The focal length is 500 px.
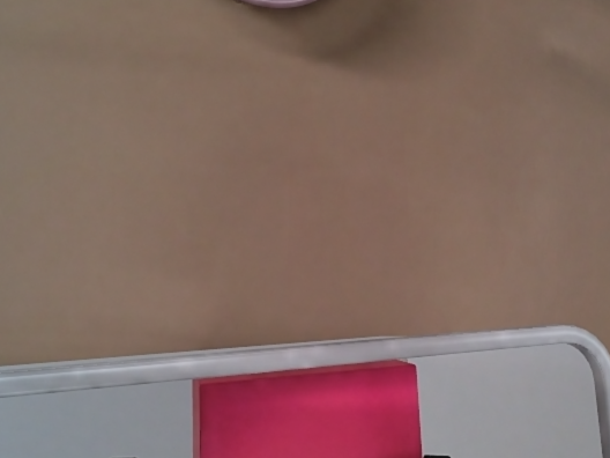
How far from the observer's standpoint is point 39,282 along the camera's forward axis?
0.184 m

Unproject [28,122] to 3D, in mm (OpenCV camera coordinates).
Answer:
(-102, -40, 190)

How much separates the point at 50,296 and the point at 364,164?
0.439ft

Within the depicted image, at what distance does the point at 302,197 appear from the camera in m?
0.212

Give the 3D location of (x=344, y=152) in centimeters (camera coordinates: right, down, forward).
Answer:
(1.8, -3.4, 21.9)

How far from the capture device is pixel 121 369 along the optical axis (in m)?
0.090

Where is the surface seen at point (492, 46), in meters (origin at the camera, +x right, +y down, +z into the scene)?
(0.094, -0.091, 0.247)

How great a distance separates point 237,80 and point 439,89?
0.095 meters

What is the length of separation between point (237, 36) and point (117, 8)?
4.8 cm

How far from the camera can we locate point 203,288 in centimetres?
19.7

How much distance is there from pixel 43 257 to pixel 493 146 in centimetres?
19.9

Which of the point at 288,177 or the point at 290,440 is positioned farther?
the point at 288,177

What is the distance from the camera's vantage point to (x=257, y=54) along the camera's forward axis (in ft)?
0.707

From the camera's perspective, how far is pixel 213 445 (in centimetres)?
12.9

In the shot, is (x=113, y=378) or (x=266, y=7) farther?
(x=266, y=7)

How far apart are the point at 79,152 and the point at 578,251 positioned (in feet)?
0.752

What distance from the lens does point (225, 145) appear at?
0.207 meters

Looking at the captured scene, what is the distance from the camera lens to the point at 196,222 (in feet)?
0.656

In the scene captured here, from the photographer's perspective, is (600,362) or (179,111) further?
(179,111)

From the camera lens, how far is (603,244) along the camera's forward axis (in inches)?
9.73

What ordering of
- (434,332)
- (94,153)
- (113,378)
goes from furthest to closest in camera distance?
(434,332) > (94,153) > (113,378)

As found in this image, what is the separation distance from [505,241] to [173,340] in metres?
0.154

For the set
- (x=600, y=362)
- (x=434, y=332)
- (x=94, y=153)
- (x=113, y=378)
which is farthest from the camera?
(x=434, y=332)
